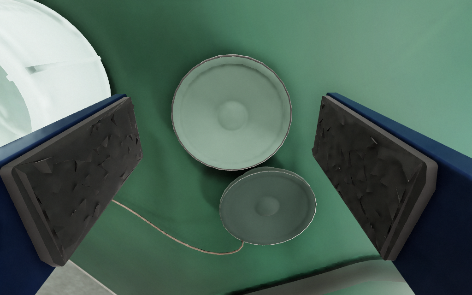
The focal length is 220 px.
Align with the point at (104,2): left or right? Left, judging by the image.
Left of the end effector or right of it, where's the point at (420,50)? Looks like right.
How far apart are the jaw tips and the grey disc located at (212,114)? Looks like 1.4 cm.
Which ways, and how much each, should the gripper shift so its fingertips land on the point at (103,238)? 8.7 cm left, 9.2 cm down and 2.9 cm forward in the hand's frame.
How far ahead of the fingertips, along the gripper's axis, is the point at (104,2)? 2.9 cm ahead.
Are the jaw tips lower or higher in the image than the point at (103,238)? The jaw tips are higher in the image.
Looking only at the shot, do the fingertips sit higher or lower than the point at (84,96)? The fingertips are lower in the shot.
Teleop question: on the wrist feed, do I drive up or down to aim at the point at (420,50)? It's up.
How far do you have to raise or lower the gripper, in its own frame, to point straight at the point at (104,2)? I'd say 4.5 cm up.
